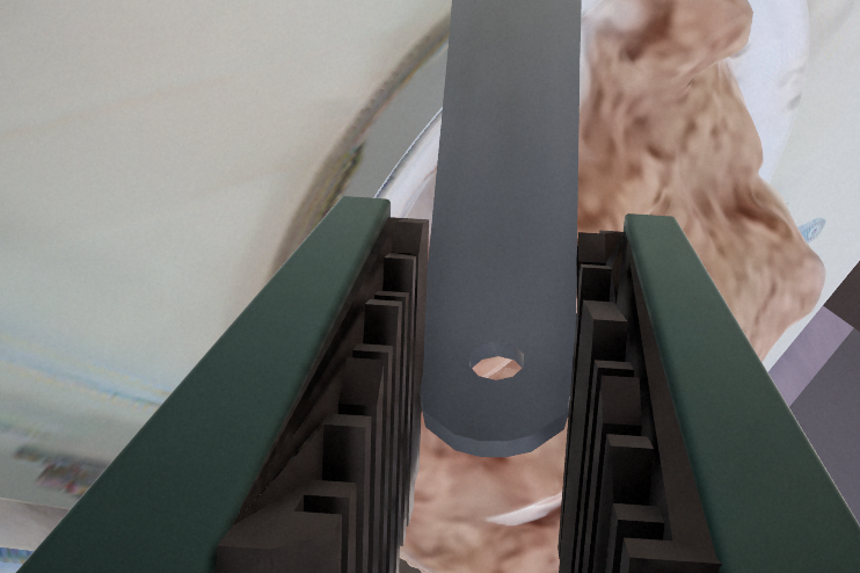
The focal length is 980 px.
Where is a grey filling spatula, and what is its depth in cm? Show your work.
Location: (493, 149)
Opposite edges: (438, 155), (578, 163)
Size in pixels = sqrt((578 - 438)**2 + (163 - 155)**2) = 140 px
Actual size ~ 1.6 cm
Distance = focal length * actual size / size in pixels = 980 * 1.6 / 140 = 11.2 cm
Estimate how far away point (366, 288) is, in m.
0.061
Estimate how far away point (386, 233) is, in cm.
7.4
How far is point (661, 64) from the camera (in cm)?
26.1
